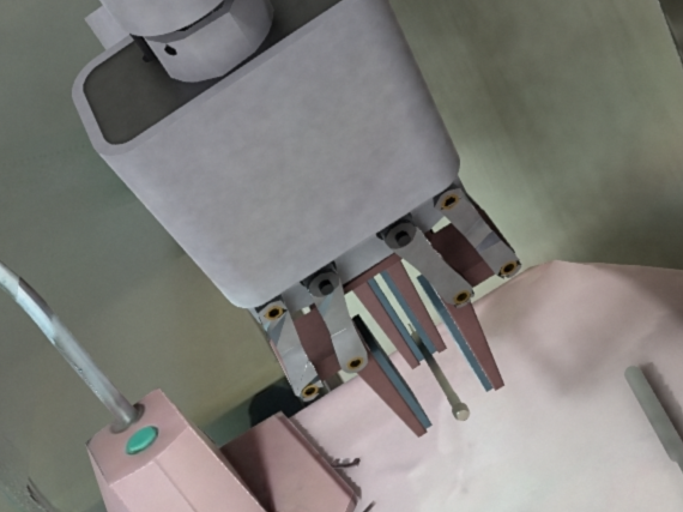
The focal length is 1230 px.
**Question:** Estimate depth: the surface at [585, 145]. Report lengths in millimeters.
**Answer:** 744

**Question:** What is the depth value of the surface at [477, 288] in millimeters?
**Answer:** 772

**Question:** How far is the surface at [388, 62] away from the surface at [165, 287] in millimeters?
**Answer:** 816

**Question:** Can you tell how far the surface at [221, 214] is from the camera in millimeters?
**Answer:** 346

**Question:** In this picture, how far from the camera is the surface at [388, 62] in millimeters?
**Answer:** 335

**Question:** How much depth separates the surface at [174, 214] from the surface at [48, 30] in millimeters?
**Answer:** 668

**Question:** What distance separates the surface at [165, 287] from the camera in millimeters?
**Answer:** 1128

